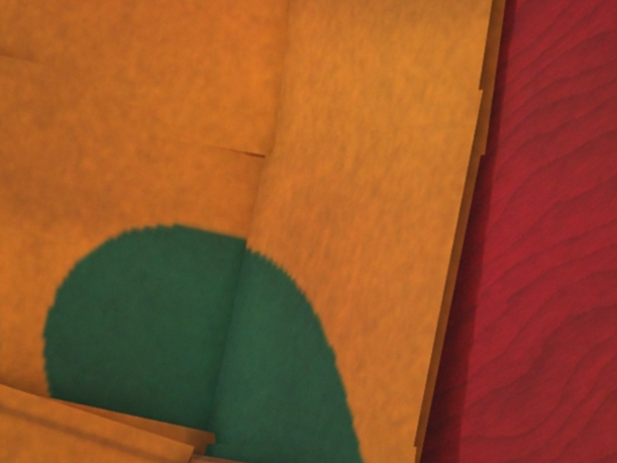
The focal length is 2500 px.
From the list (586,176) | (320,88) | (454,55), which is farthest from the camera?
(320,88)

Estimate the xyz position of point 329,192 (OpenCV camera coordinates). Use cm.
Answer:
(0.5, -0.9, 56.9)

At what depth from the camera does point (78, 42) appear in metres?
0.595

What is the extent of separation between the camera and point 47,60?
594mm

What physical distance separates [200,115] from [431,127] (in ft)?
0.227

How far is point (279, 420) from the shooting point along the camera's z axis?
55.8cm

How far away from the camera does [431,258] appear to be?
1.752 feet

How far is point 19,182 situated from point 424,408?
0.118 m

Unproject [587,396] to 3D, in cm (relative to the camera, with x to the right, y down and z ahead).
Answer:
(5.5, 3.3, 49.5)

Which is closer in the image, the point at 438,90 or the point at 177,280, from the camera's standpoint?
the point at 438,90

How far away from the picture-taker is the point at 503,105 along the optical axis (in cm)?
54.1

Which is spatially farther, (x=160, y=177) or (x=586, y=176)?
(x=160, y=177)

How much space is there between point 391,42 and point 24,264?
9.9 centimetres

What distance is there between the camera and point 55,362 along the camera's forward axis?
57.6 cm

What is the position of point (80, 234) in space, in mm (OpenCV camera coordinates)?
(-53, 1, 583)

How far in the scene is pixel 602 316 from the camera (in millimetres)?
497

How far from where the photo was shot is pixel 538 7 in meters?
0.539

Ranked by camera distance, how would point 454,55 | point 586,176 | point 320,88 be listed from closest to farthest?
point 586,176
point 454,55
point 320,88

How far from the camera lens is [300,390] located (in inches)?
21.84

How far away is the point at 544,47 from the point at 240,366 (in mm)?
105

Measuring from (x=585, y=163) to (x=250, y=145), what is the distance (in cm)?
10.6

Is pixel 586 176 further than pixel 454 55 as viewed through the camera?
No
